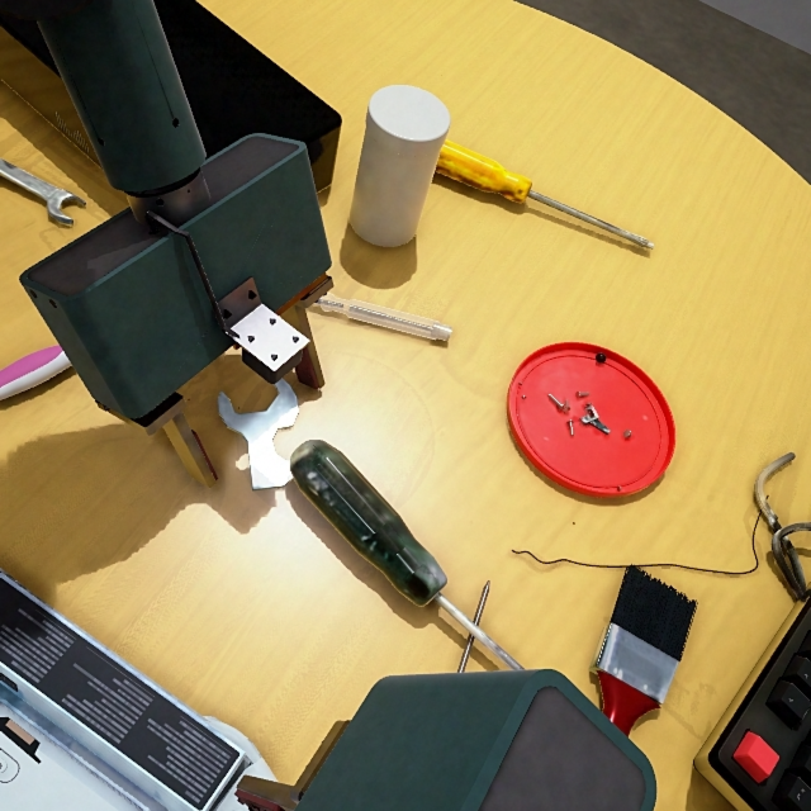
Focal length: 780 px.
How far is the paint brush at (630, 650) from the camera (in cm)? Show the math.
Real size ≈ 4.6 cm
Endpoints: (599, 638), (676, 668)
Size in the image = sqrt((676 - 599)^2 + (668 - 638)^2) = 83 px
Distance from the camera = focal length * real size / size in the image = 780 * 4.6 / 83 = 43.2 cm
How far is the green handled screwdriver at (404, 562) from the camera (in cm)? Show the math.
Real size ≈ 2.7 cm
Endpoints: (387, 578), (423, 546)
Size in the image = sqrt((423 - 387)^2 + (578 - 546)^2) = 48 px
Distance from the camera = focal length * real size / size in the image = 780 * 2.7 / 48 = 43.9 cm
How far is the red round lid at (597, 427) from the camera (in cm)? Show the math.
Real size ≈ 12.1 cm
Endpoints: (527, 357), (652, 482)
Size in the image = sqrt((652 - 527)^2 + (482 - 357)^2) = 177 px
Distance from the camera = focal length * real size / size in the image = 780 * 12.1 / 177 = 53.3 cm
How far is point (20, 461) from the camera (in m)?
0.445
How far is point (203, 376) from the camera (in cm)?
49.8
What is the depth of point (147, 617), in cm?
41.5
